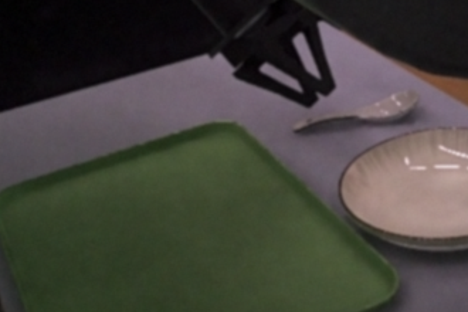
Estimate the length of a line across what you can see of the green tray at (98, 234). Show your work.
Real span ≈ 26.9 cm
Edge pixels: (24, 307), (331, 209)
Span in pixels = sqrt((331 - 24)^2 + (307 - 209)^2) = 322 px
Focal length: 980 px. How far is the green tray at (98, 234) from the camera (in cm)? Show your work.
Depth = focal length * real span / span in pixels = 980 * 26.9 / 322 = 81.9 cm
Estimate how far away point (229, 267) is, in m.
0.804
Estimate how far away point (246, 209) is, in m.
0.886
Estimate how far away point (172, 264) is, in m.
0.820
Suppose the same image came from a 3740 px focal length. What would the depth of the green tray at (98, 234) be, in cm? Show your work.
Depth = focal length * real span / span in pixels = 3740 * 26.9 / 322 = 312.4 cm
